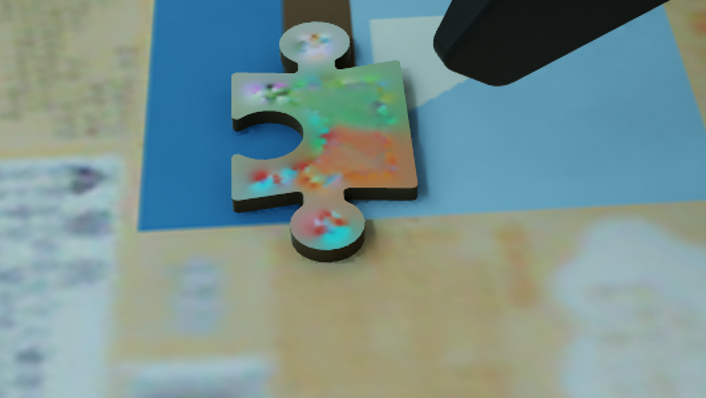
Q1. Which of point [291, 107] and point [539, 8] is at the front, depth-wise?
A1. Point [539, 8] is closer to the camera.

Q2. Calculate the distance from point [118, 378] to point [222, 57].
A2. Roughly 0.069 m in a straight line.

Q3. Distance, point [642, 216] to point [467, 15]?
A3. They're about 0.059 m apart.

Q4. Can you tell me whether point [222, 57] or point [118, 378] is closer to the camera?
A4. point [118, 378]

